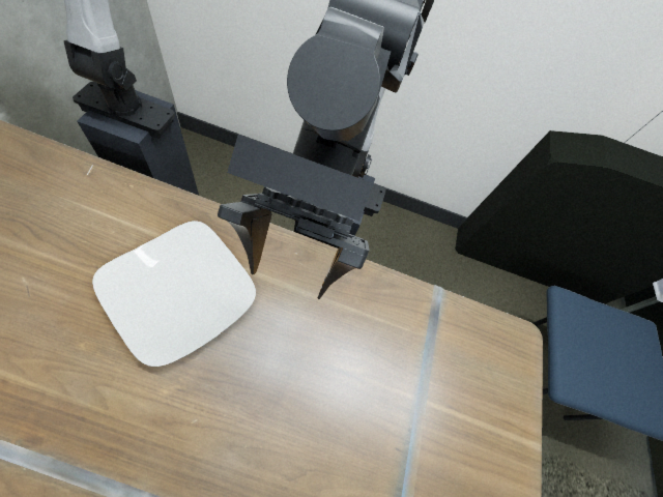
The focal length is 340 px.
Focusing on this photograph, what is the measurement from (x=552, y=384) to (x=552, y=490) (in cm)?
60.1

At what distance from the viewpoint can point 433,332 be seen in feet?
2.054

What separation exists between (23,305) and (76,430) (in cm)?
21.6

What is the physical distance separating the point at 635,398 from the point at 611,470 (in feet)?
1.888

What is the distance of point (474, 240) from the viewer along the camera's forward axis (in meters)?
1.668

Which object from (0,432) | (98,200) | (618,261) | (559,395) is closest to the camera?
(0,432)

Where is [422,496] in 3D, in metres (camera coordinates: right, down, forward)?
(0.134, 0.368, 0.501)

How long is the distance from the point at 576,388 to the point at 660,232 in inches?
29.07

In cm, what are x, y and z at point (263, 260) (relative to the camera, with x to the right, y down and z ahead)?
(-12.8, 2.2, 63.7)

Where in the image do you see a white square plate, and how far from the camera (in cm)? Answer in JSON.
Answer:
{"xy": [156, 312], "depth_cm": 55.4}

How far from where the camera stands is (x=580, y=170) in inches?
46.66

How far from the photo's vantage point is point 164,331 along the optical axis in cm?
53.8

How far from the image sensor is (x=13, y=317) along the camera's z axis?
520mm

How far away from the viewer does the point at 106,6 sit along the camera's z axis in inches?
22.85

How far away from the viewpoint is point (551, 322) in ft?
3.895

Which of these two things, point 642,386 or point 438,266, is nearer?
point 642,386

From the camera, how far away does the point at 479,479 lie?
0.524m

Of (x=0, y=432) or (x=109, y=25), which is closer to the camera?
(x=0, y=432)
